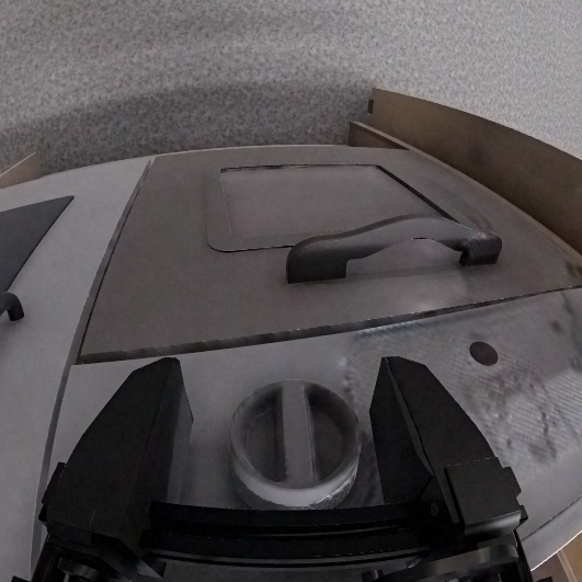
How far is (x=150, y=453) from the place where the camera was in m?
0.058

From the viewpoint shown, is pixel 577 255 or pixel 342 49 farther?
pixel 342 49

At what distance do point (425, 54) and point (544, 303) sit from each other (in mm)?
651

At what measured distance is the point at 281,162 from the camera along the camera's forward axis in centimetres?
33.7

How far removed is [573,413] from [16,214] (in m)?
0.417

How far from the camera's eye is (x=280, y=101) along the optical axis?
1.902ft

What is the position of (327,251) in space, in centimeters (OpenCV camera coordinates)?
(1.7, -1.9, 16.2)

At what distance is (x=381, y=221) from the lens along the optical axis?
16.4 cm

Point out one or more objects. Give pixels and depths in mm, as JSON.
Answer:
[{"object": "grey stove knob", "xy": [282, 468], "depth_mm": 78}]

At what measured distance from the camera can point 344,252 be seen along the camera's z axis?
0.165 m

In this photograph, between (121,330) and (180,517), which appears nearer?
(180,517)

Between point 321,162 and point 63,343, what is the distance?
0.297m

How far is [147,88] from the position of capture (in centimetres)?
50.5

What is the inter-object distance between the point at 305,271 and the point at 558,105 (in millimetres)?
1049

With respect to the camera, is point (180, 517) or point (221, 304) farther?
point (221, 304)

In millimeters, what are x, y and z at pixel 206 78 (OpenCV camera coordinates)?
(-147, -380, 523)

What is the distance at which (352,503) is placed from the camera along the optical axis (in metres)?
0.085

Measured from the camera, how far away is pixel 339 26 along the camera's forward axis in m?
0.508
